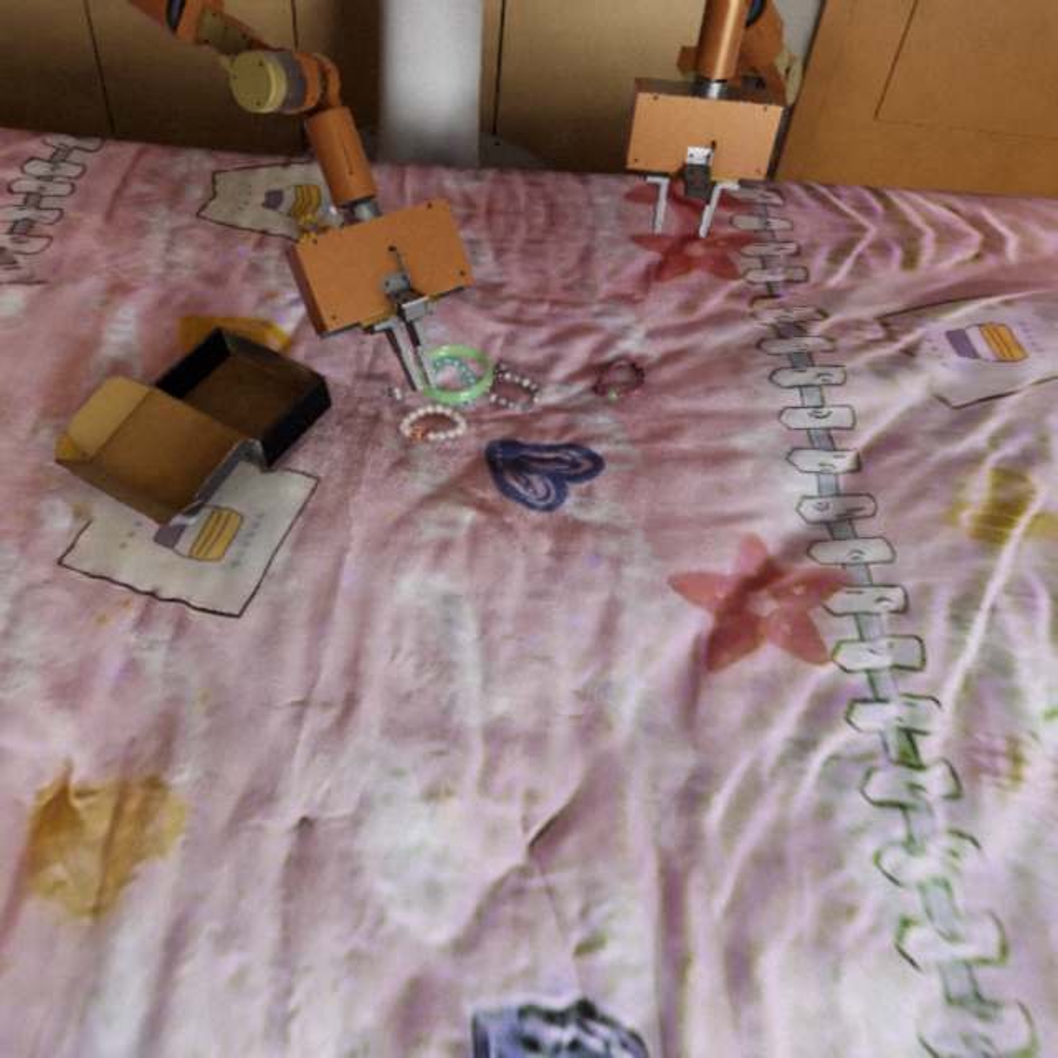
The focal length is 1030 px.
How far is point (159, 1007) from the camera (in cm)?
69.6
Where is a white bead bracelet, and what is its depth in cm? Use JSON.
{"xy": [410, 430], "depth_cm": 109.6}
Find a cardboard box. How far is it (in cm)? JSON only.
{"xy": [169, 447], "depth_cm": 102.9}
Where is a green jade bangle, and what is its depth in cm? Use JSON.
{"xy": [447, 349], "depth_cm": 104.1}
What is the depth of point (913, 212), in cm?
144.2
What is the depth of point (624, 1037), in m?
0.707
